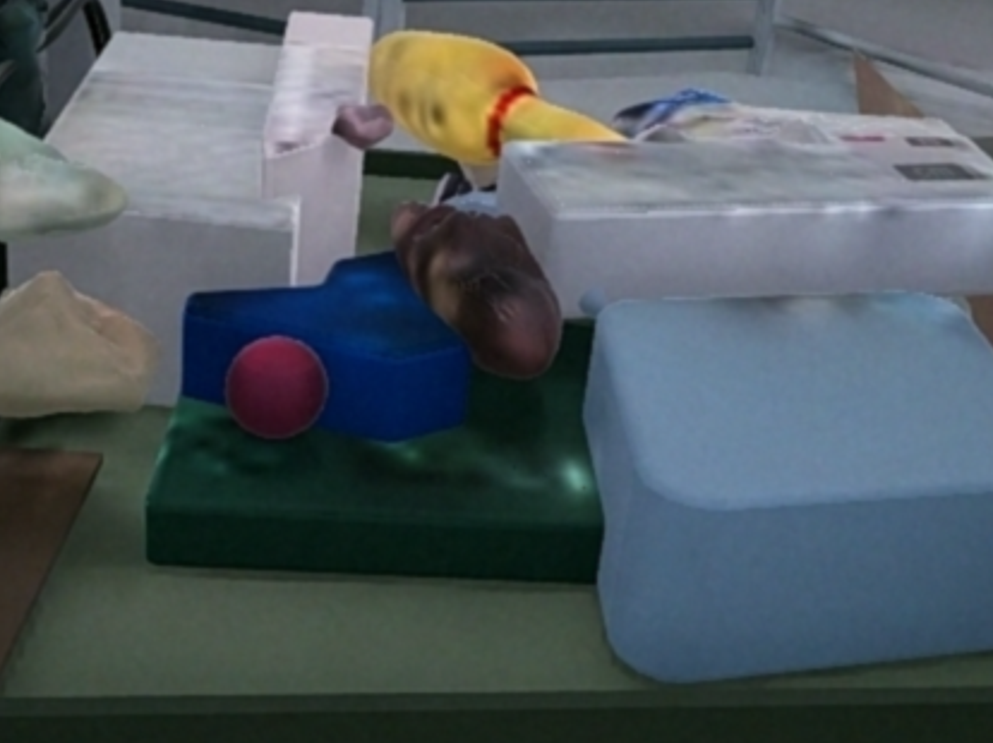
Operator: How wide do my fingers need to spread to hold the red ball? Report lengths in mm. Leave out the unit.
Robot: 23
